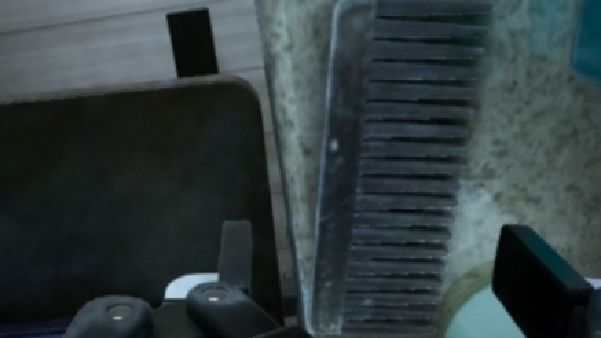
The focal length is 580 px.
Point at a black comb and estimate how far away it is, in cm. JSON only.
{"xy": [354, 47], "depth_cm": 22.2}
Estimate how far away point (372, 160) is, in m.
0.241
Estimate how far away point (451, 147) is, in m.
0.239
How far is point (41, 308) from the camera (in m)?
0.400
